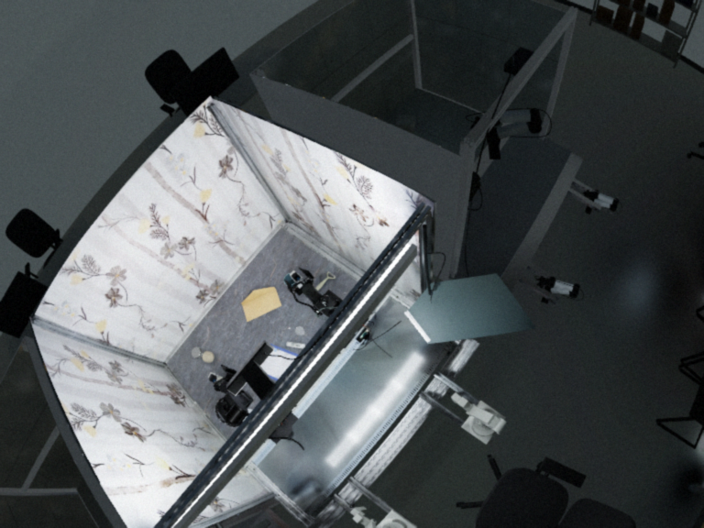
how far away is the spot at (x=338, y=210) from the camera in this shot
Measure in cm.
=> 149 centimetres
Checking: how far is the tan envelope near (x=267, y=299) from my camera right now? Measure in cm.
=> 196 centimetres
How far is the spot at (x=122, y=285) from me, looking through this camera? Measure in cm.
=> 147 centimetres
